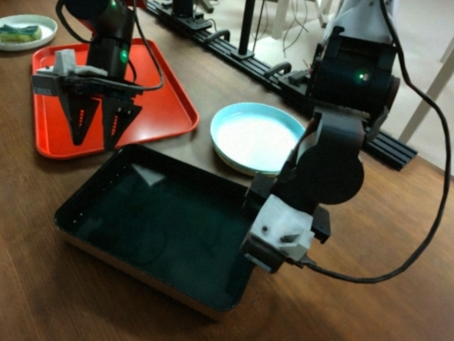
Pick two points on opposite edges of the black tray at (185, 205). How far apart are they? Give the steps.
Real span ≈ 18.5 cm
Opposite edges: (136, 278), (195, 166)
Span in the image = sqrt((195 - 136)^2 + (278 - 166)^2) = 127 px
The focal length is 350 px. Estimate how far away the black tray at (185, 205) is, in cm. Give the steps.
Distance = focal length * real span / span in the image = 350 * 18.5 / 127 = 51.0 cm
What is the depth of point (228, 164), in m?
0.60
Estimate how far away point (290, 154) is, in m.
0.40
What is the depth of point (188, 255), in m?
0.47
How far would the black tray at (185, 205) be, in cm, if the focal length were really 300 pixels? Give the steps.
Distance = focal length * real span / span in the image = 300 * 18.5 / 127 = 43.7 cm
